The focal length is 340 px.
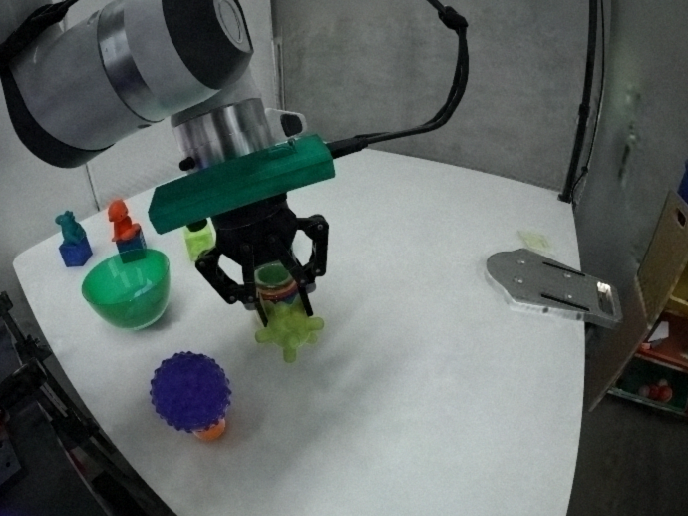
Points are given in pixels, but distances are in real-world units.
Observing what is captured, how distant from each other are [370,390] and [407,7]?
46.11 inches

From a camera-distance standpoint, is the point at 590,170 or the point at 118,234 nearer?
the point at 118,234

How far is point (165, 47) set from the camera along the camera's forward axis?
139mm

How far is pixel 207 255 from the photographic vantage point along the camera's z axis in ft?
1.05

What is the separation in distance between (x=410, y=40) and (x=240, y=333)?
1.08 m

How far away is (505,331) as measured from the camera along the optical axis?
1.573ft

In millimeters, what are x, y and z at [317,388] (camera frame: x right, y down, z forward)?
(-32, 161, 402)

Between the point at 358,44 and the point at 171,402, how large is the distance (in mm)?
1270

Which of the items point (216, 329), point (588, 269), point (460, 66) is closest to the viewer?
point (460, 66)

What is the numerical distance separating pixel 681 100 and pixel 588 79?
45.2 cm

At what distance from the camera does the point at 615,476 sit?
70.1 centimetres

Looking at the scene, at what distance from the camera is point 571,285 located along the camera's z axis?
0.54m

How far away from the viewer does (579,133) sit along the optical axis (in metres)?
0.80

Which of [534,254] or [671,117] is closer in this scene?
[534,254]

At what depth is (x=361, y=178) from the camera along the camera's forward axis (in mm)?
1019

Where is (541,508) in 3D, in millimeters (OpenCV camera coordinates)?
(209, 262, 251)

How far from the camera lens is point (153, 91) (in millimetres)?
158
